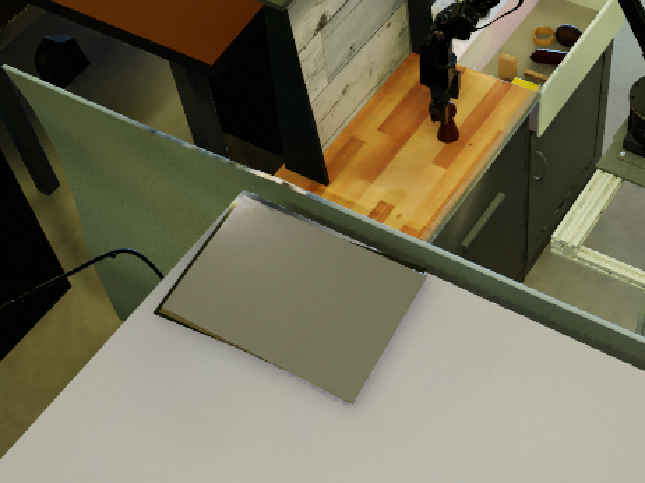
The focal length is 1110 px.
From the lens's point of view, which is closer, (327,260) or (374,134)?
(327,260)

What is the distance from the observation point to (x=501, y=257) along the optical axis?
2104mm

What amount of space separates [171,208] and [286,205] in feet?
1.101

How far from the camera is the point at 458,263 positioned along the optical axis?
144.5 centimetres

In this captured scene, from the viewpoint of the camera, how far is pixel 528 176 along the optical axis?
205.0cm

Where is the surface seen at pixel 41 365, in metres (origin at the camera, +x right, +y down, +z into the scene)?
(-0.583, 0.257, 2.317)

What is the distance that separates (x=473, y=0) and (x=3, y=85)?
1183 millimetres

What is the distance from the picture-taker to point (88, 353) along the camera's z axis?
91.31 inches

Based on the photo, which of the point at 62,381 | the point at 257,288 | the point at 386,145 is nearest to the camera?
the point at 257,288

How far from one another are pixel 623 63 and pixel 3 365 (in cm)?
158.2

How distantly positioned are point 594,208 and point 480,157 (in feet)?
0.785

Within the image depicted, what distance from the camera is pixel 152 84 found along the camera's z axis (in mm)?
2820

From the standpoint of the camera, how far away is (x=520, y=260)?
221.1 centimetres

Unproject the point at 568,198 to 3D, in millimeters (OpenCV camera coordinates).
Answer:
(519, -90, 2324)

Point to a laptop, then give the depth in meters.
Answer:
(291, 270), 1.473 meters

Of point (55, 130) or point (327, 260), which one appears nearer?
point (327, 260)

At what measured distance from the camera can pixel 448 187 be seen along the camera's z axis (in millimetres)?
1765

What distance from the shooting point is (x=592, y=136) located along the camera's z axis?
2.301 metres
